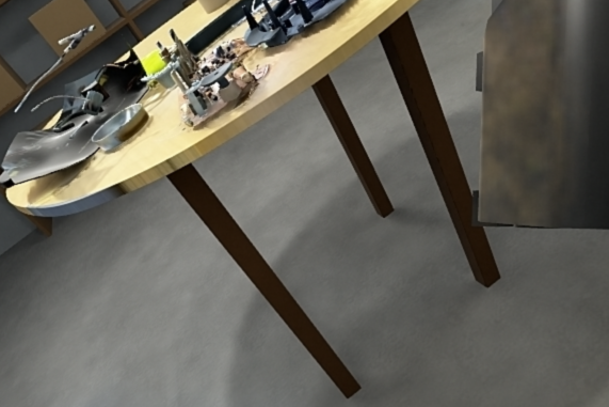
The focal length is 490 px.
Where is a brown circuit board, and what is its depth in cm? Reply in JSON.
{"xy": [222, 85], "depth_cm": 59.6}
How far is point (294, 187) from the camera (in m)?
2.019
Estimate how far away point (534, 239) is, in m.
1.246
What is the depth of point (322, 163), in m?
2.038
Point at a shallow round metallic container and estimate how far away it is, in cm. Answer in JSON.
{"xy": [111, 139], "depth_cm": 72.1}
